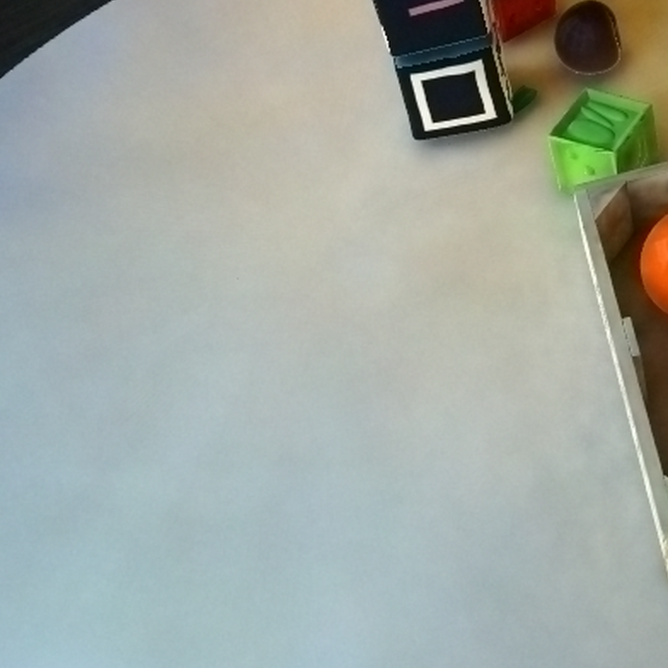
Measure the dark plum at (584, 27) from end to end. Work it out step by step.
Real size ≈ 5.4 cm
Edge pixels: (580, 1), (593, 73)
Size in pixels = √((593 − 580)² + (73 − 1)²) = 73 px
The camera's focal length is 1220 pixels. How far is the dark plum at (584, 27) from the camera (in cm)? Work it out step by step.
Depth = focal length × real size / size in pixels = 1220 × 5.4 / 73 = 90.2 cm
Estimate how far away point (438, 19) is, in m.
0.88
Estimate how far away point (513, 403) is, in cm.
79.9
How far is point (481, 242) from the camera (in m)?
0.89
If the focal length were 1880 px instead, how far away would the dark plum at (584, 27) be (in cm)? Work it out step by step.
Depth = focal length × real size / size in pixels = 1880 × 5.4 / 73 = 139.1 cm
